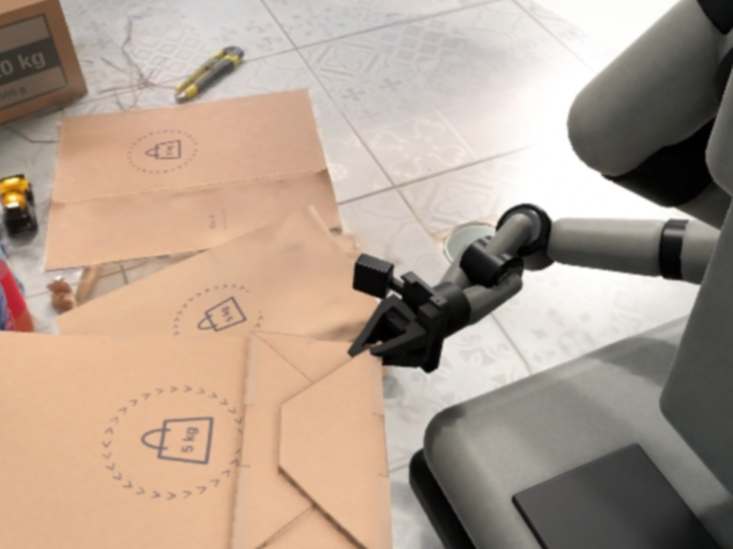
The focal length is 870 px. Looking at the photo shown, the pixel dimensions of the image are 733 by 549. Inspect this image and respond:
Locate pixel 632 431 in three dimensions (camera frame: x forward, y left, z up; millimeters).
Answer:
(924, -276, -163)

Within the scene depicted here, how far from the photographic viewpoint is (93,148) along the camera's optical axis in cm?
161.2

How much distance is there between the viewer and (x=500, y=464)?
0.898 meters

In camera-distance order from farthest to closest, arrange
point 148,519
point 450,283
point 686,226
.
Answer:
1. point 450,283
2. point 686,226
3. point 148,519

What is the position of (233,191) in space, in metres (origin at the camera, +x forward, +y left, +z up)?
(1.518, 0.232, 0.145)

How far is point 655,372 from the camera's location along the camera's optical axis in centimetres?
97.8

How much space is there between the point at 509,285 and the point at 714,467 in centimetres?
28.8

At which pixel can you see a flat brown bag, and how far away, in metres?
[116, 172], 1.559 metres

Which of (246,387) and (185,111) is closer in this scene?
(246,387)

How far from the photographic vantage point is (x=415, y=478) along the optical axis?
1.004 m

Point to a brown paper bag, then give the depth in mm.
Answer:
(226,496), 762 mm

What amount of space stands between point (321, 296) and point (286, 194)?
1.120 ft

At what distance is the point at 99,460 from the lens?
0.777 m

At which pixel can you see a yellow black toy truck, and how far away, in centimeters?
(16,213), 142.3 centimeters

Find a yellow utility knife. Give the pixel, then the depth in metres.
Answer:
(224, 58), 1.787 metres

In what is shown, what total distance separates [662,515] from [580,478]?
0.265ft

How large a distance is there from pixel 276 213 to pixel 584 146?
852 millimetres

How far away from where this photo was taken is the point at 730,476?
2.424ft

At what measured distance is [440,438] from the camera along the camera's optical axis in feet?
3.064

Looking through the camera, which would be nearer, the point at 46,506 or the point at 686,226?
the point at 46,506

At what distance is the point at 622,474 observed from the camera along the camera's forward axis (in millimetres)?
881
